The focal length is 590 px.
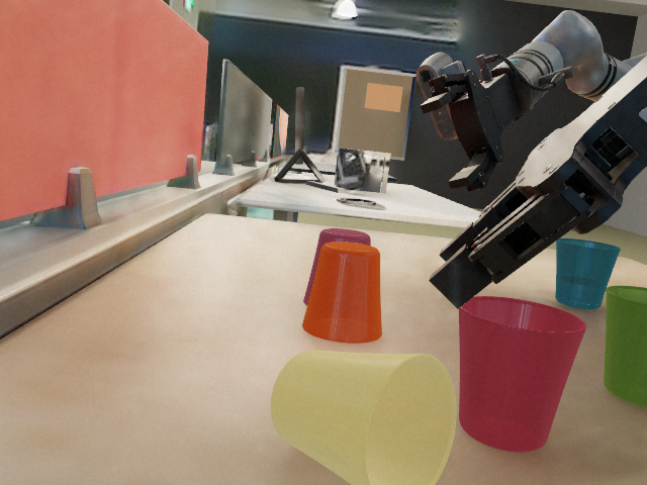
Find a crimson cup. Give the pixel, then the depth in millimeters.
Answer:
(540, 342), 330 millimeters

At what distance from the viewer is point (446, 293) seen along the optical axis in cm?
25.1

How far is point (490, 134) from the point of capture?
1.726ft

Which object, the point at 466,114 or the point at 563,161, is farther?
the point at 466,114

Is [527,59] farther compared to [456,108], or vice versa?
[527,59]

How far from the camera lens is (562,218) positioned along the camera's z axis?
0.21 meters

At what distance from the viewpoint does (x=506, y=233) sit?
22.0cm

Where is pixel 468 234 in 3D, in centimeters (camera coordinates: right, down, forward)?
(6.8, -0.4, 27.7)

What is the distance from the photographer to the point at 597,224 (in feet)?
0.67

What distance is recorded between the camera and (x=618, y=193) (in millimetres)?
206

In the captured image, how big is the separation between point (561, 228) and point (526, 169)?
53 millimetres

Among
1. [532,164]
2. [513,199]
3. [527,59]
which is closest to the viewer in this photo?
[532,164]

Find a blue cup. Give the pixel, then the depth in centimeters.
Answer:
(578, 273), 73.1 centimeters

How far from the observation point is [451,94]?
1.600 ft

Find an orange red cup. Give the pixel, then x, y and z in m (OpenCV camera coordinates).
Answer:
(349,278), at (0.023, 0.032, 0.519)

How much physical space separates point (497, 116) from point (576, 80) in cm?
30.2

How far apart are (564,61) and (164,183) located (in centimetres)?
121.2

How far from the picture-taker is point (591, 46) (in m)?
0.69

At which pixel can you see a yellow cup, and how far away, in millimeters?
(387,418), 340 millimeters

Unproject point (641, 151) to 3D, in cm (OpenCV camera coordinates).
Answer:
(11.6, -3.3, 21.4)
